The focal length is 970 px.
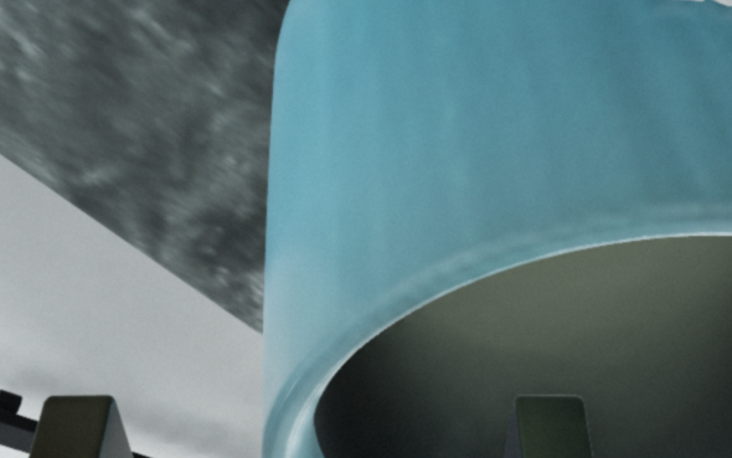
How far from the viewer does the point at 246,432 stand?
1758 millimetres

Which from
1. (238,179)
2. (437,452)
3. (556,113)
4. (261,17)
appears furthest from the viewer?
(238,179)

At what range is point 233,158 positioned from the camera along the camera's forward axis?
0.188 metres

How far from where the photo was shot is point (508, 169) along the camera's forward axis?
0.088 metres

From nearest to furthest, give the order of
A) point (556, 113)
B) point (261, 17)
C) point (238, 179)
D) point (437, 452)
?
point (556, 113) < point (437, 452) < point (261, 17) < point (238, 179)

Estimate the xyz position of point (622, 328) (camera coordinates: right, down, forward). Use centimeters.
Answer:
(4.3, 1.7, 16.3)

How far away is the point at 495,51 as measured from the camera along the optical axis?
0.328 feet

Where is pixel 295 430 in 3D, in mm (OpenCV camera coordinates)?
(-7, 21, 102)

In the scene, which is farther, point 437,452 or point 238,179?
point 238,179

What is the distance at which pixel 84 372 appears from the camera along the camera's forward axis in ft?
5.343

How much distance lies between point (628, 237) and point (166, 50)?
11.0 centimetres

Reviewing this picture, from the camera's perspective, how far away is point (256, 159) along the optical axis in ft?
0.617

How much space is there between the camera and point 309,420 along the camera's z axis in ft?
0.342

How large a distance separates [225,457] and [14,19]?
1723mm

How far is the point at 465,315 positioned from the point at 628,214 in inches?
3.44

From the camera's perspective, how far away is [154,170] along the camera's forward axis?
19.0cm

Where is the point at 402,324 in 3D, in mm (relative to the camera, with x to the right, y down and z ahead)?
(6, 15, 157)

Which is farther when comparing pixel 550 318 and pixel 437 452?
pixel 550 318

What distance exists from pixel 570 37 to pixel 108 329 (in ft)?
5.007

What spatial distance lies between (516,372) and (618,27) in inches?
3.02

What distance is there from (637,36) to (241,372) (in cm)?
157.8

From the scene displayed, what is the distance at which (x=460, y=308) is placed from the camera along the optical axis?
16.8 cm
